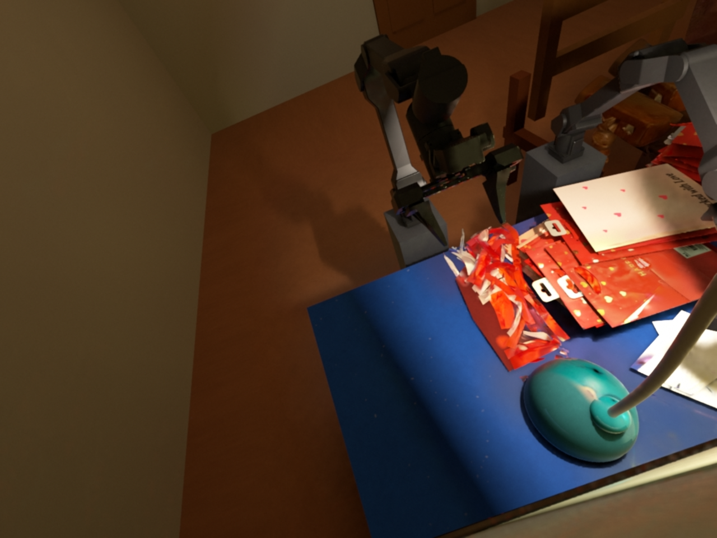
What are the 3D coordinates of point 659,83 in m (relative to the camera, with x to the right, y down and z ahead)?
(0.845, -0.520, 0.887)

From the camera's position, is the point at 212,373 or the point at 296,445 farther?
the point at 212,373

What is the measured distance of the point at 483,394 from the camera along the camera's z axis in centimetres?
59.4

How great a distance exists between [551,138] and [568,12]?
61.3cm

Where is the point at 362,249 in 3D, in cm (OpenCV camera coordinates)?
(1.8, -9.7, 153.7)

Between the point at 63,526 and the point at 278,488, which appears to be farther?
the point at 278,488

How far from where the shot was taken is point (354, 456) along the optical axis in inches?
23.39

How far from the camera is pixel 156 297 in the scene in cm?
135.7

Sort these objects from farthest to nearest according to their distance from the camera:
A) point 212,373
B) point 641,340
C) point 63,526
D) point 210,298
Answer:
point 210,298
point 212,373
point 63,526
point 641,340

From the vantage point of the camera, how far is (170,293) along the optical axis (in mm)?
1459

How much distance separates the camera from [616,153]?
56.78 inches

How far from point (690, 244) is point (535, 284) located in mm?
275

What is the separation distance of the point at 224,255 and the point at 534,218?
1575 millimetres

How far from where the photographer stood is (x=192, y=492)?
3.592 feet

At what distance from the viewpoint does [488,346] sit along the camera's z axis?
2.108 ft

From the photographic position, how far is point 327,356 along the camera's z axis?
2.397 feet

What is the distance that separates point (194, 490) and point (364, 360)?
90.7 centimetres

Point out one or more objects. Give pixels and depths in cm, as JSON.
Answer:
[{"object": "white card", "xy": [612, 204], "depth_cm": 66.0}, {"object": "wooden chair", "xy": [554, 64], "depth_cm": 123.3}, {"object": "teal desk lamp", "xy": [586, 416], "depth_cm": 47.4}, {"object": "loose red ribbon", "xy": [527, 317], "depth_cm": 61.9}]
